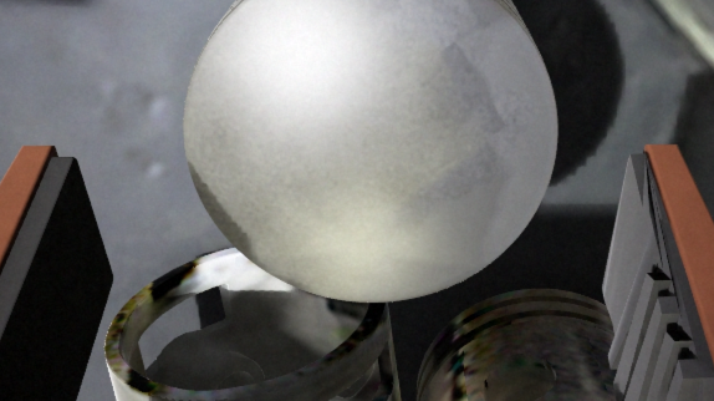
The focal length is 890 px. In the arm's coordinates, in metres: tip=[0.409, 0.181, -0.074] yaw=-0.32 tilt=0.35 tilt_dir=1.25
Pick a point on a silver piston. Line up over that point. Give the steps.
Silver piston: at (407, 177)
Where the gripper would land: (355, 197)
Gap right in the picture ≈ 0.007 m
Gap up in the picture ≈ 0.003 m
Picture right, in the arm's axes = (cos(yaw), sin(yaw)) = (cos(-0.32), sin(-0.32)) = (0.949, -0.315)
Picture up, in the arm's axes = (-sin(yaw), cos(yaw)) = (0.315, 0.949)
Move = gap right × picture right + gap up × picture up = 0.007 × (0.949, -0.315) + 0.003 × (0.315, 0.949) = (0.008, 0.001) m
Target = tip + move = (0.409, 0.181) + (0.008, 0.001) = (0.417, 0.182) m
Distance to move = √(0.008² + 0.001²) = 0.008 m
Lined up before moving (within 0.02 m)? 0.008 < 0.02, so yes
